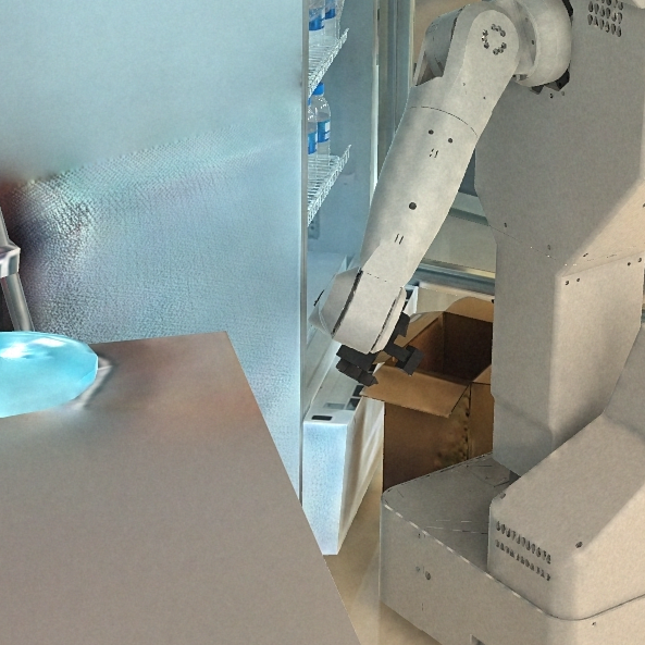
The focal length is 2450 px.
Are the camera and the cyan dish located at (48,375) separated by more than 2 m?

yes

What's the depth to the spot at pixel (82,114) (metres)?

3.92

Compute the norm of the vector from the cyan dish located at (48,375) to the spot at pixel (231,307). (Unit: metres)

0.82

